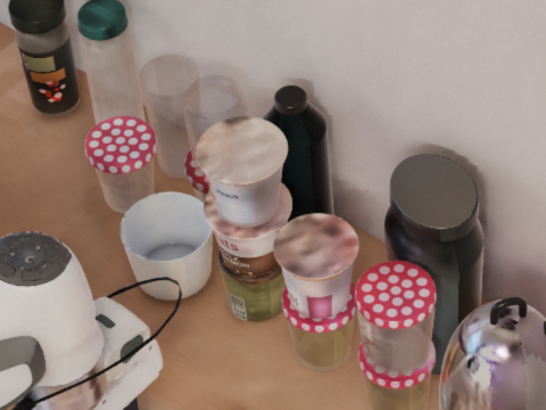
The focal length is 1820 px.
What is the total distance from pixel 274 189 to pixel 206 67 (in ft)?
0.912

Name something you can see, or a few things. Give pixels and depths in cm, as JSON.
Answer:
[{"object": "oatmeal tub", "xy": [313, 238], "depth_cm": 181.5}]

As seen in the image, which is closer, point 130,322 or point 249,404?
point 130,322

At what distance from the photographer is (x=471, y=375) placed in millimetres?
1682

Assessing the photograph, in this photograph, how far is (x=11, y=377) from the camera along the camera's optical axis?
1.558 meters

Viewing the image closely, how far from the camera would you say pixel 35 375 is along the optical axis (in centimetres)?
157.3

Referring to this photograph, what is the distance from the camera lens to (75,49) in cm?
222.6

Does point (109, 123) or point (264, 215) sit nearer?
point (264, 215)

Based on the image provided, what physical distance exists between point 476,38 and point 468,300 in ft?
0.912

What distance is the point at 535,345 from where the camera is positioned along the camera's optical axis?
5.474ft

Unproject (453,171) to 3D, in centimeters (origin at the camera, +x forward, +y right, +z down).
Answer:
(178.5, 17.7, -3.3)

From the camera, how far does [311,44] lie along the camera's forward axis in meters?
1.886

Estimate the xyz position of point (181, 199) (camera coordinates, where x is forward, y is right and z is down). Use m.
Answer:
(1.999, -0.101, -0.006)

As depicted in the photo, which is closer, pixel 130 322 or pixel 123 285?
pixel 130 322

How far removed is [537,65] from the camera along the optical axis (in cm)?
166.6

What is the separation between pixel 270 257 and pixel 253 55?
0.233m

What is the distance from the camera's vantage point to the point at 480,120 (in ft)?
5.820

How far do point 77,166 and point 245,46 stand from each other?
29.0 cm
